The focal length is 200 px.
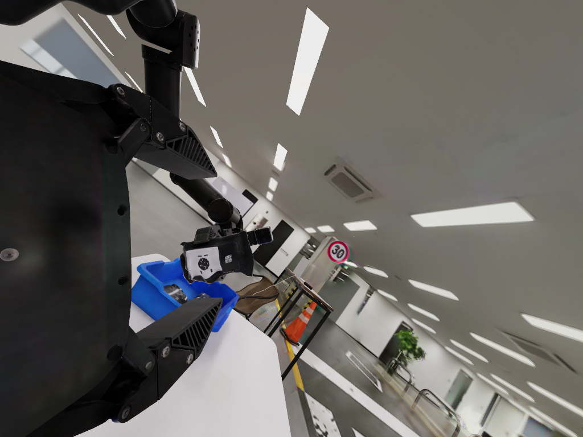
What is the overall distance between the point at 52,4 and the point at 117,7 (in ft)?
0.29

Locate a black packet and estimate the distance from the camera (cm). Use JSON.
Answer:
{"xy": [229, 247], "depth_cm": 36.1}

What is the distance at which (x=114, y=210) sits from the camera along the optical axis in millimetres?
66

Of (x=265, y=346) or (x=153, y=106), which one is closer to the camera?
(x=153, y=106)

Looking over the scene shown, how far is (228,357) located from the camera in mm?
527

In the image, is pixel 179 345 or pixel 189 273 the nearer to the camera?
pixel 179 345

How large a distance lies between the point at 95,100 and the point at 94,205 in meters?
0.05

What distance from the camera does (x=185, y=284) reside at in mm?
709

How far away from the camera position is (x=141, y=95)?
0.318 feet

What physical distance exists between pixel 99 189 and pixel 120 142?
34mm

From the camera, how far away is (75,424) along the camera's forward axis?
0.218 feet

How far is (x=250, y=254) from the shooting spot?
1.204 feet

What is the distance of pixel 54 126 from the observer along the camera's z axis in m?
0.05

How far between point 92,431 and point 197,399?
6.40 inches

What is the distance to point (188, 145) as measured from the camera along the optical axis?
0.13 metres

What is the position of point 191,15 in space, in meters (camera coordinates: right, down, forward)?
(-0.235, -0.479, 0.472)

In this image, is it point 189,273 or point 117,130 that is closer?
point 117,130

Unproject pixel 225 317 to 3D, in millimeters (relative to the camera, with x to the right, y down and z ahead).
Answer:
(-171, 256, 517)
